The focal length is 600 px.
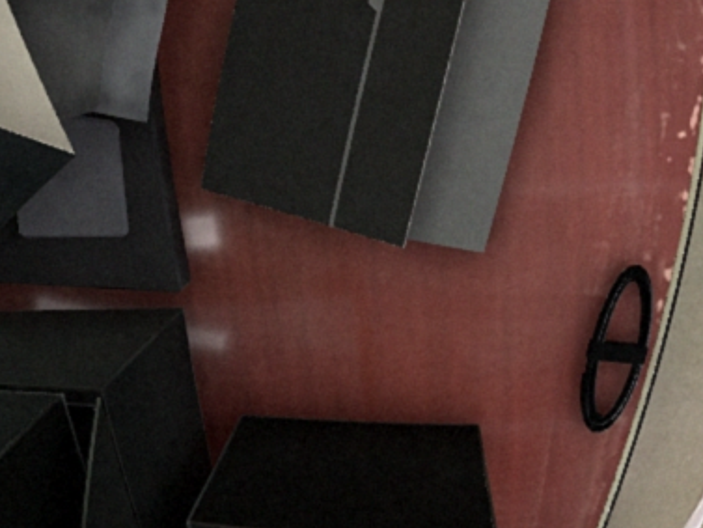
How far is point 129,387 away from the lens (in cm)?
17.3

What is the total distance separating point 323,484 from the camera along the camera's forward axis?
186mm

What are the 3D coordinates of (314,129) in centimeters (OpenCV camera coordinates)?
(-1.1, -4.0, 17.7)

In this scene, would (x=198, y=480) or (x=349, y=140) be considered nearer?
(x=349, y=140)

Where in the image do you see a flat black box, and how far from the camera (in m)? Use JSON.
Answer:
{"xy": [424, 99], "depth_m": 0.164}

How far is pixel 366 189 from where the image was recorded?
0.576 feet

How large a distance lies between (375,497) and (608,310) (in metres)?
0.104

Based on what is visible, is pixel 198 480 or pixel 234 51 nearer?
pixel 234 51

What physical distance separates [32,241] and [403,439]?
0.160 meters

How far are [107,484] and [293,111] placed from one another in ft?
0.401

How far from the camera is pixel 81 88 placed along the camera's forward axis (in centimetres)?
16.9

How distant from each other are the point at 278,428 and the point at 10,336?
0.358ft

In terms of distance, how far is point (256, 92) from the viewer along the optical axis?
0.182 metres

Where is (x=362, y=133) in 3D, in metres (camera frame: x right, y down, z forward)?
(0.003, -0.038, 0.172)

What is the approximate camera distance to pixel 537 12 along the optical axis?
0.170m

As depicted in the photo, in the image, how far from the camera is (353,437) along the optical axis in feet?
0.702

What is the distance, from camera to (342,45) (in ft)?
0.555
